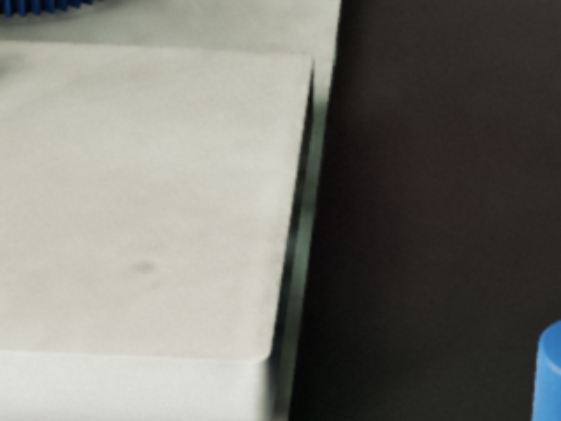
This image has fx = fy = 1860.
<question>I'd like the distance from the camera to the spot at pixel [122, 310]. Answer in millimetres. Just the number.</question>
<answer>300</answer>
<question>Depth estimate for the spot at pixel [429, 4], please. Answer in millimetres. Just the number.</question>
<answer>445</answer>
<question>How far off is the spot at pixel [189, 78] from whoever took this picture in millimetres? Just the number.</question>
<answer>368</answer>
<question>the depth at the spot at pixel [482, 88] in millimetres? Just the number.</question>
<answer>409</answer>
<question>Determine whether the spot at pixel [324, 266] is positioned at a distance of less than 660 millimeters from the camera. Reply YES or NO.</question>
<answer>YES</answer>
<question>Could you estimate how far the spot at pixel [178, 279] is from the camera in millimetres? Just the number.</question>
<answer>308</answer>
